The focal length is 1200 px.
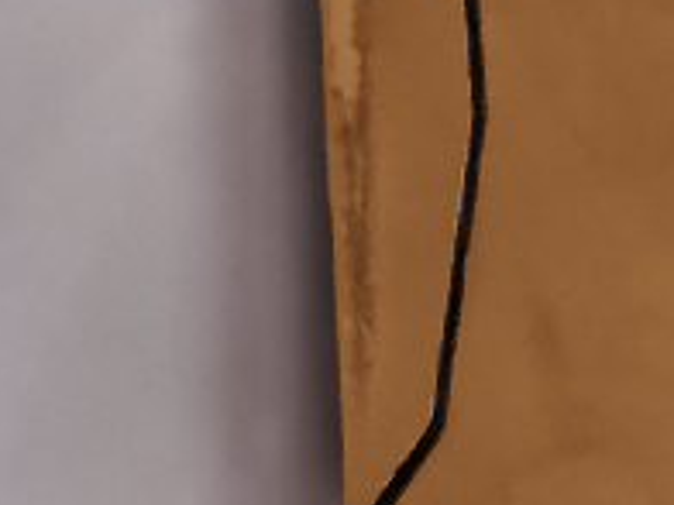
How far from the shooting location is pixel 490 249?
0.178 meters

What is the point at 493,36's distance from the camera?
0.170 meters

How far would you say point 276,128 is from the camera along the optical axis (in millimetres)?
187

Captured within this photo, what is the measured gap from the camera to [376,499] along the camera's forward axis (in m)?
0.197

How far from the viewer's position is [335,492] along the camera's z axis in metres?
0.203

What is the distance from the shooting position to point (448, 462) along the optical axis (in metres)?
0.186

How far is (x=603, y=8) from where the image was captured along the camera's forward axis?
6.66 inches

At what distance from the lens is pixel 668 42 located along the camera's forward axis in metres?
0.170

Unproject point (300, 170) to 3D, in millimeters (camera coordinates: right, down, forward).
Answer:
(-6, -13, 188)

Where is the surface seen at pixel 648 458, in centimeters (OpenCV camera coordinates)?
(4.8, 3.2, 18.6)

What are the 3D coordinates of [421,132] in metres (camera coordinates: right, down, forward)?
(0.012, -0.018, 0.173)

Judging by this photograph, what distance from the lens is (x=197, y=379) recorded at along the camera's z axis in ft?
0.648
